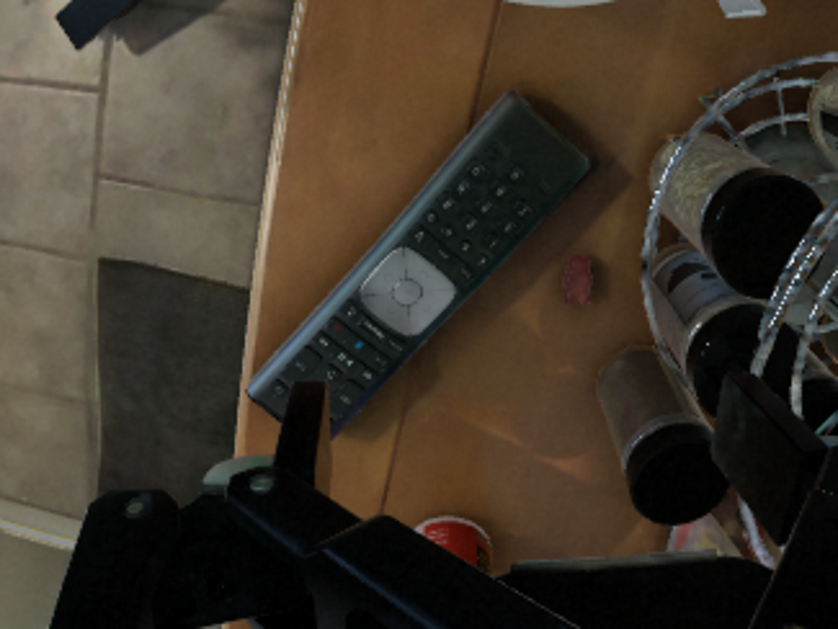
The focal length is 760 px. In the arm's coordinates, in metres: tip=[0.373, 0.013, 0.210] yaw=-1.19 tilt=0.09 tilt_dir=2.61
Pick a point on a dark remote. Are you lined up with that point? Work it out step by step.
Dark remote: at (426, 271)
Going straight down, the gripper lands at: (486, 207)
Error right in the picture ≈ -0.025 m
Error up in the picture ≈ -0.030 m
Picture right, in the arm's axes = (cos(yaw), sin(yaw)) = (cos(-1.19), sin(-1.19)) = (0.372, -0.928)
Picture up, in the arm's axes = (-sin(yaw), cos(yaw)) = (0.928, 0.372)
Move = error right × picture right + error up × picture up = -0.025 × (0.372, -0.928) + (-0.030) × (0.928, 0.372) = (-0.037, 0.012) m
Goal = tip + move = (0.373, 0.013) + (-0.037, 0.012) = (0.336, 0.025) m
Distance to move = √((-0.037)² + 0.012²) = 0.039 m
Lined up (within 0.02 m)? 0.039 ≥ 0.02, so no
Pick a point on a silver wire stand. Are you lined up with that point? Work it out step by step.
Silver wire stand: at (772, 145)
Going straight down, the gripper lands at: (486, 207)
Error right in the picture ≈ 0.132 m
Error up in the picture ≈ 0.032 m
Picture right, in the arm's axes = (cos(yaw), sin(yaw)) = (cos(-1.19), sin(-1.19)) = (0.372, -0.928)
Picture up, in the arm's axes = (-sin(yaw), cos(yaw)) = (0.928, 0.372)
Move = error right × picture right + error up × picture up = 0.132 × (0.372, -0.928) + 0.032 × (0.928, 0.372) = (0.079, -0.111) m
Goal = tip + move = (0.373, 0.013) + (0.079, -0.111) = (0.452, -0.098) m
Distance to move = √(0.079² + (-0.111)²) = 0.136 m
Lined up (within 0.02 m)? 0.136 ≥ 0.02, so no
